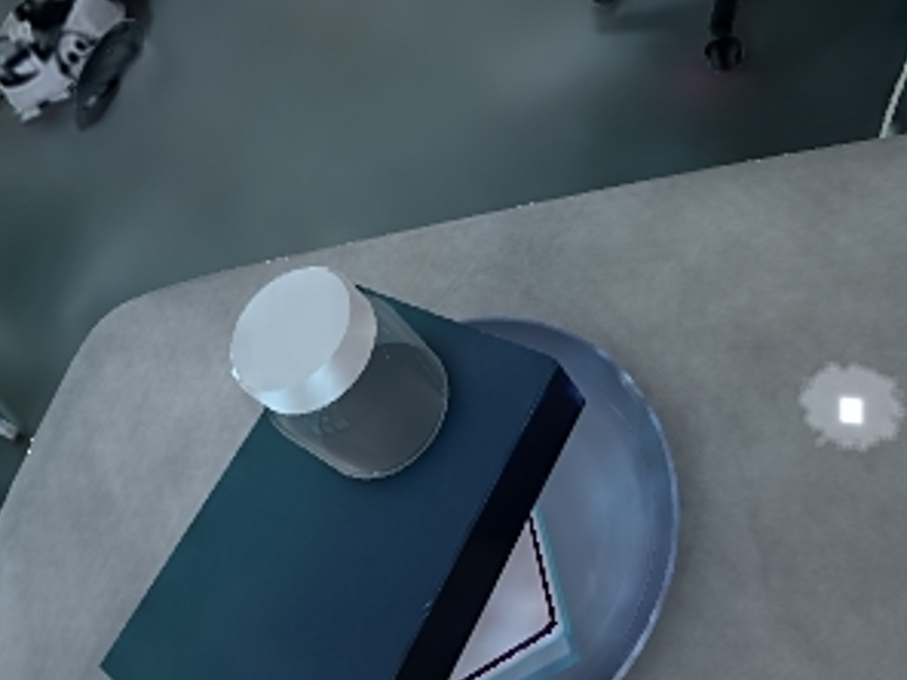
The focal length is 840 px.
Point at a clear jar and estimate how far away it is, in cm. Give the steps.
Position in the image: (409, 411)
Edges: (318, 456), (422, 342)
Apparent size = sqrt((422 - 318)^2 + (456 - 342)^2) = 154 px
Physical size: about 7.3 cm
Depth = focal length * physical size / apparent size = 840 * 7.3 / 154 = 39.8 cm
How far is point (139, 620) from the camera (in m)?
0.440
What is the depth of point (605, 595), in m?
0.454
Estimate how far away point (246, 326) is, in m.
0.393
